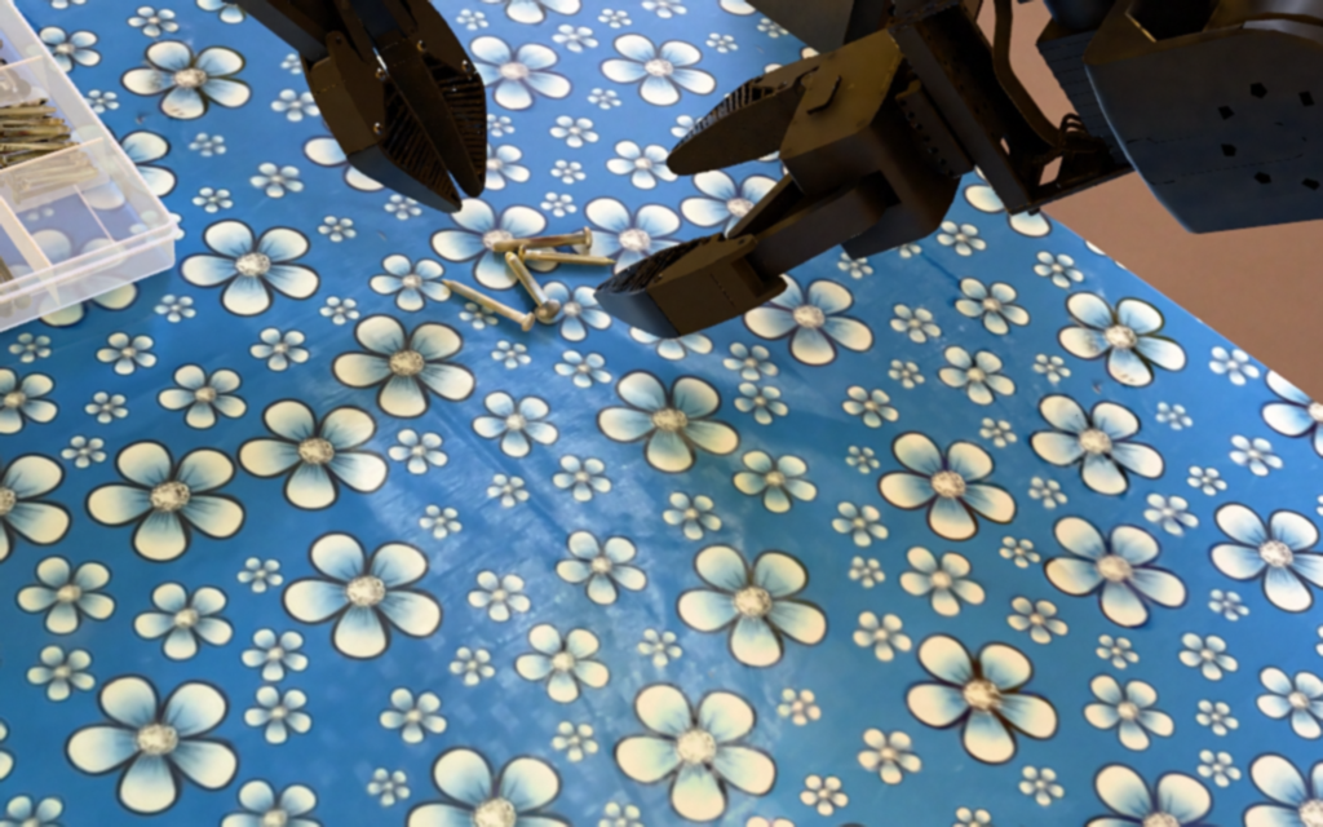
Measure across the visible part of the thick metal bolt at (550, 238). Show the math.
Real size ≈ 4.5 cm
Endpoints: (498, 240), (593, 237)
Size in the image = sqrt((593 - 498)^2 + (240 - 237)^2) = 95 px
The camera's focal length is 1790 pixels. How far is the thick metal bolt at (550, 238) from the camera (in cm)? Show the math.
Distance from the camera = focal length * real size / size in the image = 1790 * 4.5 / 95 = 84.8 cm
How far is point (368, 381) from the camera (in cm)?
80.3
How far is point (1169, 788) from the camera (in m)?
0.72
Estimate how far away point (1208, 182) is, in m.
0.59
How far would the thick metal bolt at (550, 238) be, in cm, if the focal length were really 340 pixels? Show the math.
Distance from the camera = focal length * real size / size in the image = 340 * 4.5 / 95 = 16.1 cm
